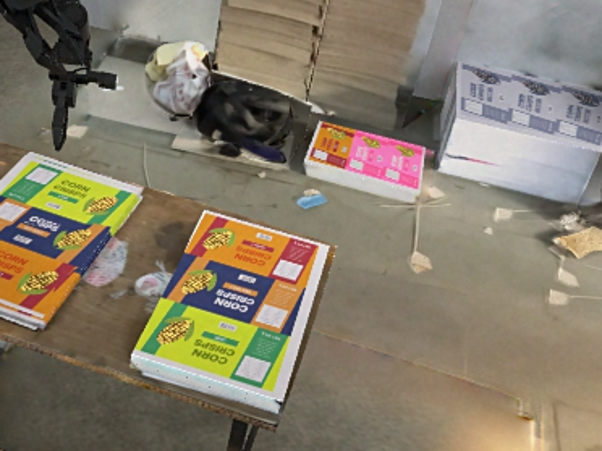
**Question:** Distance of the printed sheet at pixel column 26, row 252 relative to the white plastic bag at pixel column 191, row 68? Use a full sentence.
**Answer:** From the white plastic bag at pixel column 191, row 68 to the printed sheet at pixel column 26, row 252 it is 1.94 m.

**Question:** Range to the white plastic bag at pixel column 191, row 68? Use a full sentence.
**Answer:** The picture puts the white plastic bag at pixel column 191, row 68 at a depth of 3.57 m.

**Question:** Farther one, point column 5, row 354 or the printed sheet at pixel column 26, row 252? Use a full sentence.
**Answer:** Of point column 5, row 354 and the printed sheet at pixel column 26, row 252, the one farther from the camera is point column 5, row 354.

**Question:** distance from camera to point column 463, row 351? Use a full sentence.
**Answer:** The picture puts point column 463, row 351 at a depth of 2.83 m.

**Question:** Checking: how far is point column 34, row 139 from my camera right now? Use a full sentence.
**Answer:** The distance between the camera and point column 34, row 139 comes out to 3.27 m.

